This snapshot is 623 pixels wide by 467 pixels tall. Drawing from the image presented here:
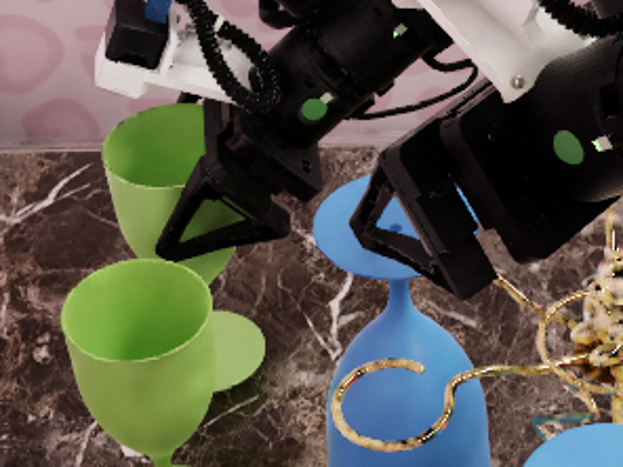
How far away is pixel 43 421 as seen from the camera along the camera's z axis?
1.299m

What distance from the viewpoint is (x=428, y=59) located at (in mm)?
1171

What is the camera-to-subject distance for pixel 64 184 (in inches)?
58.17

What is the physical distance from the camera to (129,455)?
1.272 meters

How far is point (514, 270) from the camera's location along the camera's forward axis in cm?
137.3

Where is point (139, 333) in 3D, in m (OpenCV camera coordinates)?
(-0.098, 0.057, 1.188)

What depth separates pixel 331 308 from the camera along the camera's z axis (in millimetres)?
1358

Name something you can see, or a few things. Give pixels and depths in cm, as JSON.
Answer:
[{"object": "gold wine glass rack", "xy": [609, 346], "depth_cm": 89.2}]

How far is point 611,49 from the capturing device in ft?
2.519

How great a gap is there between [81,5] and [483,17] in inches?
29.29

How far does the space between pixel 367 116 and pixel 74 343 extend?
0.735 ft

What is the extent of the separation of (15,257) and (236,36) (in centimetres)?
33.1

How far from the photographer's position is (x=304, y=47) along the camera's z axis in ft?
3.798

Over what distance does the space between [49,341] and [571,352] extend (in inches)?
13.23

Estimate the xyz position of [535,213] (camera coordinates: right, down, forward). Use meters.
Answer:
(0.086, -0.008, 0.801)
